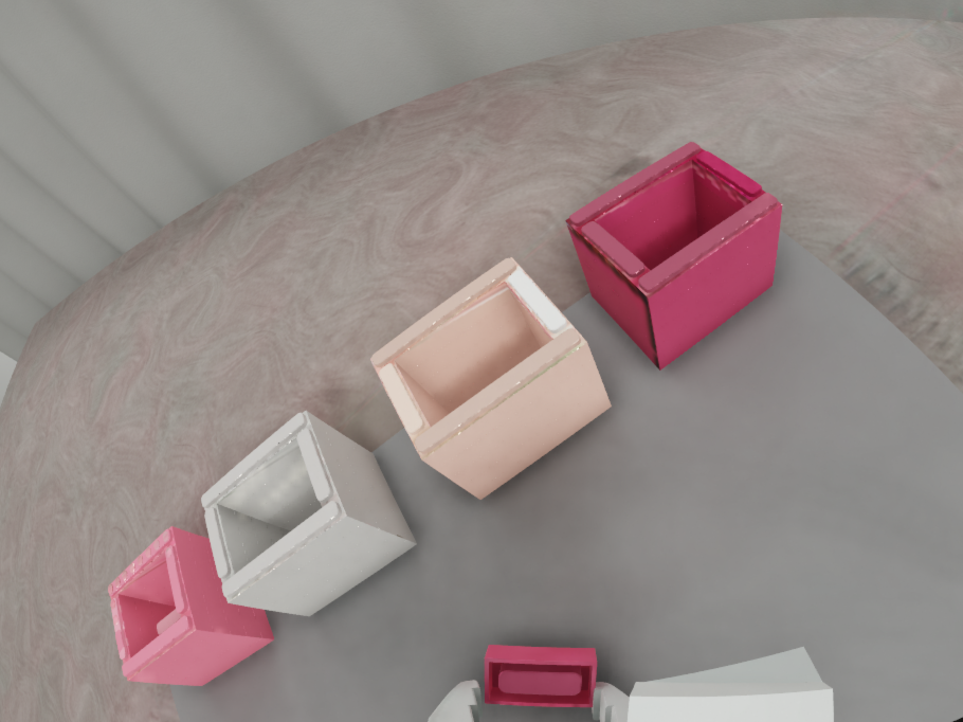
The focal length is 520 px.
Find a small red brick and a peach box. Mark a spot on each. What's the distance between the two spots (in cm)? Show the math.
Small red brick: at (543, 665), depth ≈ 13.9 cm
Peach box: at (468, 396), depth ≈ 21.3 cm
Difference in the image plane ≈ 8.6 cm
Depth difference = 21.3 − 13.9 = 7.4 cm
Distance = √(difference in the image plane² + depth difference²) = √(8.6² + 7.4²) = 11.3 cm
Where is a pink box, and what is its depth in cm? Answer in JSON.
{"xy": [164, 621], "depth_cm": 16.5}
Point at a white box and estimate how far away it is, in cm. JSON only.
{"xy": [258, 515], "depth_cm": 19.4}
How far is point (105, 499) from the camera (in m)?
0.285
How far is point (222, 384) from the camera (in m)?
0.283
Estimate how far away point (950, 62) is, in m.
0.224
